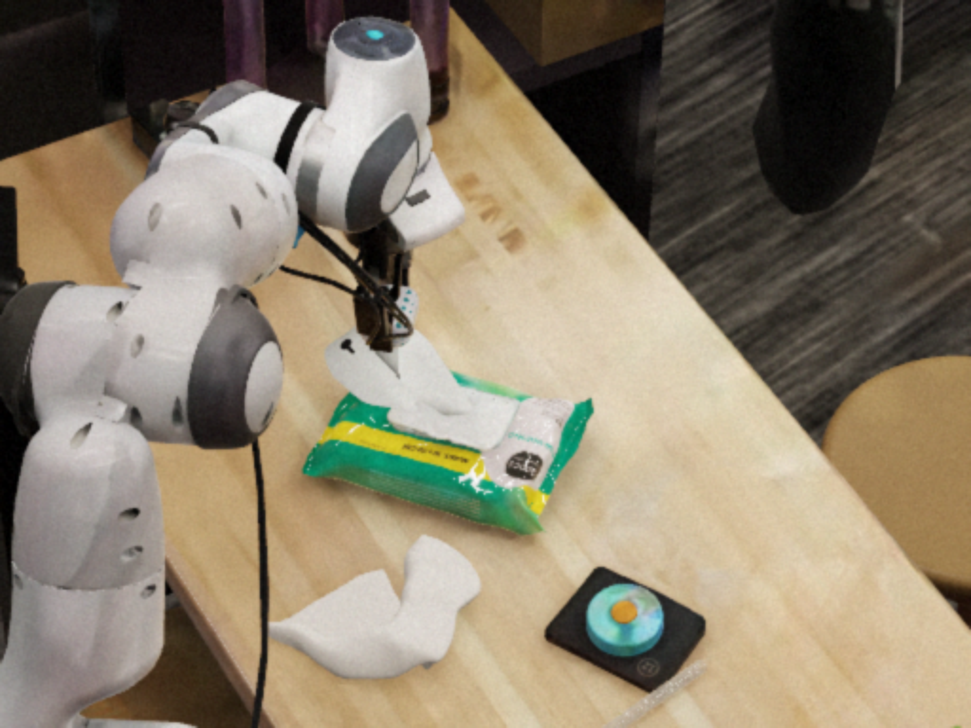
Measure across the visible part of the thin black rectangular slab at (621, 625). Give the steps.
Actual span: about 12.2 cm
Edge pixels: (569, 599), (686, 659)
Apparent span = sqrt((686 - 569)^2 + (659 - 599)^2) = 131 px
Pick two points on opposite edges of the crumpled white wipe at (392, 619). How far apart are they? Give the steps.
Actual span: about 16.8 cm
Edge pixels: (318, 663), (476, 572)
Apparent span = sqrt((476 - 318)^2 + (663 - 572)^2) = 182 px
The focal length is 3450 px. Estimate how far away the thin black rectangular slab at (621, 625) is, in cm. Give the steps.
Depth = focal length * actual span / apparent span = 3450 * 12.2 / 131 = 321.3 cm
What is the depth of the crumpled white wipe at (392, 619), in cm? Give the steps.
Depth = focal length * actual span / apparent span = 3450 * 16.8 / 182 = 318.5 cm
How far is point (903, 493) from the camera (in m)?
3.650
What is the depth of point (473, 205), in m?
3.482
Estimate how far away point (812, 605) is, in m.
3.123
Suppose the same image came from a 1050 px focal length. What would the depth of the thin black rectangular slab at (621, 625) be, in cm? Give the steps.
Depth = focal length * actual span / apparent span = 1050 * 12.2 / 131 = 97.8 cm
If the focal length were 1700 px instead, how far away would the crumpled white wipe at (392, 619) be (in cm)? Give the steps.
Depth = focal length * actual span / apparent span = 1700 * 16.8 / 182 = 156.9 cm
